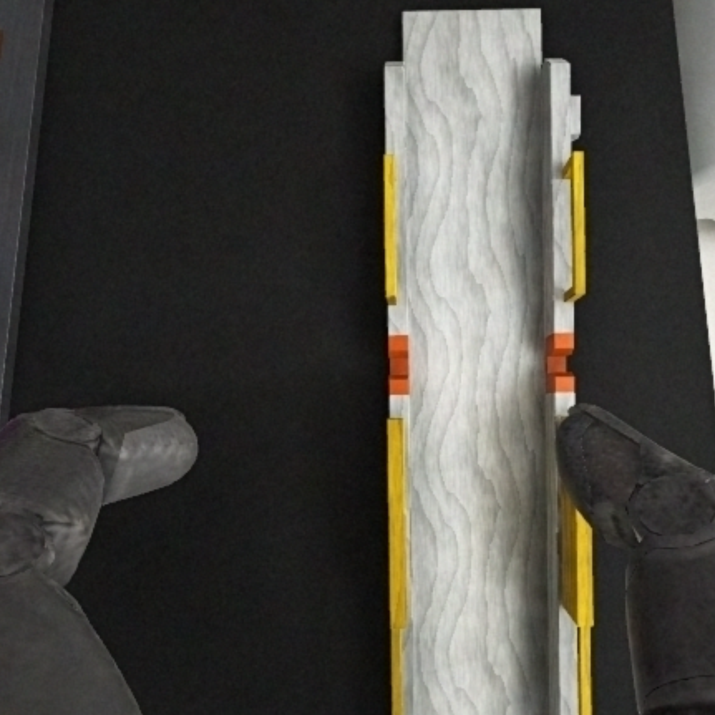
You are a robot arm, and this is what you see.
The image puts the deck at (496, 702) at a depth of 18.2 centimeters.
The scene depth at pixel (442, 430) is 19.2 centimeters.
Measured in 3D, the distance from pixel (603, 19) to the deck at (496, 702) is 22.7 centimeters.
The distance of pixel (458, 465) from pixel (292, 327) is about 7.1 centimeters.
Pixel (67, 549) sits 8.1 centimeters from the camera.
